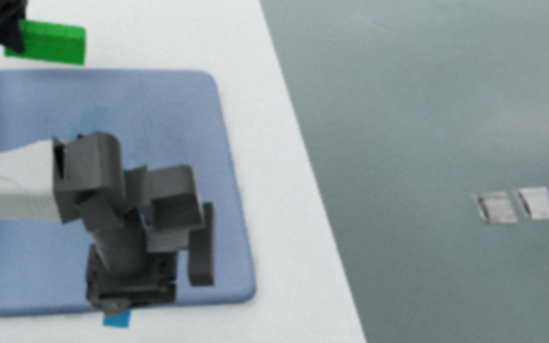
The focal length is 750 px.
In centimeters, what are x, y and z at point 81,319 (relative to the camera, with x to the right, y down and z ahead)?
(-26.1, 20.0, 99.1)

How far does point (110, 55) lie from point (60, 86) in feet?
0.450

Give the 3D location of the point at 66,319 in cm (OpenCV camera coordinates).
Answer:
(-28.0, 19.9, 98.5)

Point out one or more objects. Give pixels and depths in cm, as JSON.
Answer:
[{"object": "green block", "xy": [64, 36], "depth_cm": 114.5}]

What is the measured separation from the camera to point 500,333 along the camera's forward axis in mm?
2069

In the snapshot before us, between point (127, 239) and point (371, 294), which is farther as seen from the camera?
point (371, 294)

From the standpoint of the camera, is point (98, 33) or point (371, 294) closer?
point (98, 33)

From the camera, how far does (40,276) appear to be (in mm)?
987

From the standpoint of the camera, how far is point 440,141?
8.072 feet

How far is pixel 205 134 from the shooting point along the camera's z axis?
3.982ft

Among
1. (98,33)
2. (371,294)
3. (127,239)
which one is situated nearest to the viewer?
(127,239)

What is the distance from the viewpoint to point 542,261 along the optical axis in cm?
225.6

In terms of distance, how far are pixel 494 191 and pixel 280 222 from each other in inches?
54.04

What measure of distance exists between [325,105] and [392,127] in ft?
0.726

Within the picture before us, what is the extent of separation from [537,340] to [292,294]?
1208 mm

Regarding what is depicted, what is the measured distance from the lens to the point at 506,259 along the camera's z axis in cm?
222.8

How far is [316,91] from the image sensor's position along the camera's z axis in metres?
2.470

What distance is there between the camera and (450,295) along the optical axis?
2.103m
